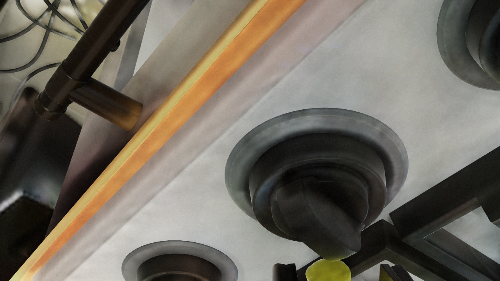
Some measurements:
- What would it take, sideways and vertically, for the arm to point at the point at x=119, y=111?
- Left 9.1 cm, then up 5.0 cm
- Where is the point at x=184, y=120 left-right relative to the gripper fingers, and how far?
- Left 5.0 cm
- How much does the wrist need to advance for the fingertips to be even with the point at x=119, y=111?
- 9.0 cm
